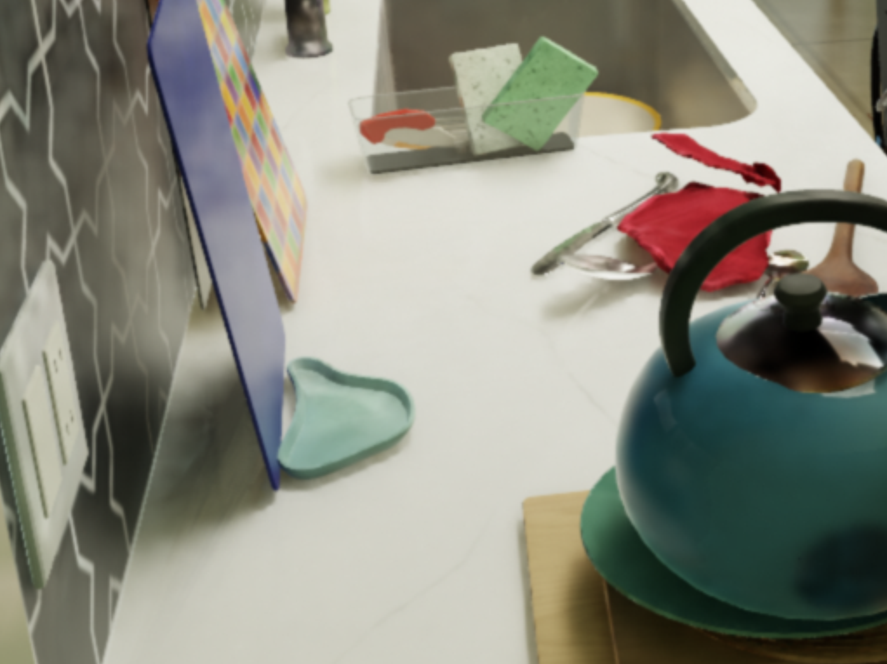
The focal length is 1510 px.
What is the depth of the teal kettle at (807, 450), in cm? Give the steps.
Physical size ≈ 21.8 cm
Edge pixels: (775, 615), (859, 193)
Size in the image = √((859 − 775)² + (615 − 193)²) = 430 px
Depth = focal length × physical size ÷ size in the image = 1510 × 21.8 ÷ 430 = 76.6 cm
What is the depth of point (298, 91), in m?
1.725
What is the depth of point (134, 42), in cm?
107.1
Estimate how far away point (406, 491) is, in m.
0.974
